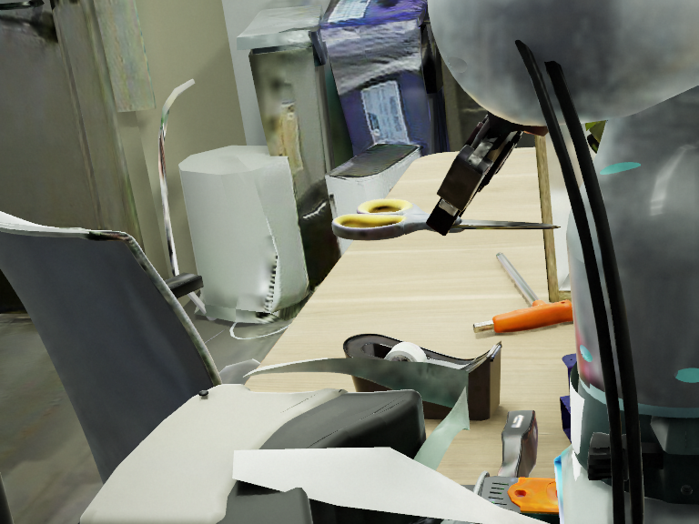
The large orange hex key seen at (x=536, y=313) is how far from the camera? Approx. 1372 millimeters.
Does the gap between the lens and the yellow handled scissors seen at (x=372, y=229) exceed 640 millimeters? Yes.
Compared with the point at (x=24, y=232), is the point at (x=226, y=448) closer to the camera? Yes.
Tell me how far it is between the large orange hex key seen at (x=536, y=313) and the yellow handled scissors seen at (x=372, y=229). Approx. 349 millimeters.
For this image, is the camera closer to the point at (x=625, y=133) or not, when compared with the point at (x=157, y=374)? Yes.
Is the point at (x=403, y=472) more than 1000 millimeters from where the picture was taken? No.
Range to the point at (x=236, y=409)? Approx. 692 millimeters.
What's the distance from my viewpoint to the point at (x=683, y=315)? Approx. 535 millimeters.
